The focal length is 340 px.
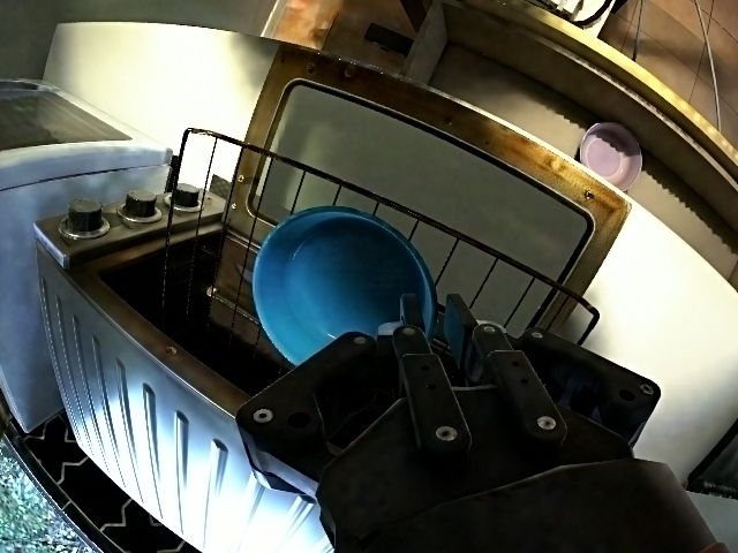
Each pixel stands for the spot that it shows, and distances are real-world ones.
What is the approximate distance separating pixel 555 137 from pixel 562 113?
0.045 meters

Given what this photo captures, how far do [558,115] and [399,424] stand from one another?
1.860 ft

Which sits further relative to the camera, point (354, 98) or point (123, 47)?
point (123, 47)

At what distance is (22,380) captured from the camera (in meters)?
0.266

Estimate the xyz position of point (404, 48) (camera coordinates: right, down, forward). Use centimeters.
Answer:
(12.0, -77.9, 99.0)

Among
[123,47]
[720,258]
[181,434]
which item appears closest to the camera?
[181,434]

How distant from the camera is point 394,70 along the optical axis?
112.3 cm

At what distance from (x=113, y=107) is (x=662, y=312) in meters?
0.863

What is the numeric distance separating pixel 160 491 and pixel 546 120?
0.696 metres

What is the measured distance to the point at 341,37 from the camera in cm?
112.5

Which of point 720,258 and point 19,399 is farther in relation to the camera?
point 720,258

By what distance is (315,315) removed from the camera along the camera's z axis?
0.242 metres

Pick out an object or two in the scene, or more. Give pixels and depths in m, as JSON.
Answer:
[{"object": "oven wire rack", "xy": [503, 257], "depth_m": 0.193}]

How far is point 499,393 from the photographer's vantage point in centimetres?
9.0

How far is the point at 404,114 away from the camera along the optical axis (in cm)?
25.8

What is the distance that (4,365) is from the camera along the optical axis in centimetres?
23.1

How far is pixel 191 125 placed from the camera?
1.287 feet

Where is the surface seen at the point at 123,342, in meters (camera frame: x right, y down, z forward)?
(-0.145, 0.039, 0.165)
